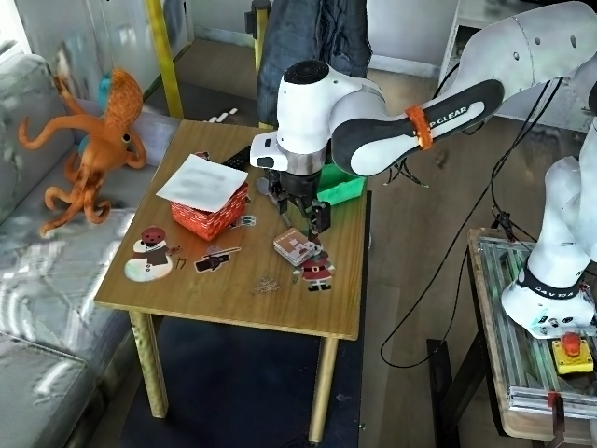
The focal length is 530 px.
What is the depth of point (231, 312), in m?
1.002
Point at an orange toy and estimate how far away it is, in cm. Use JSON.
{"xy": [103, 146], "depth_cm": 185.3}
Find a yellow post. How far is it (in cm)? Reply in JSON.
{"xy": [164, 70], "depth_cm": 246.2}
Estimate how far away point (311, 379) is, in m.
1.495
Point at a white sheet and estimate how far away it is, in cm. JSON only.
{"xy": [202, 177], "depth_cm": 112.8}
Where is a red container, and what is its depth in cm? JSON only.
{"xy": [212, 222], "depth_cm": 108.4}
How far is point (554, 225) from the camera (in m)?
1.116
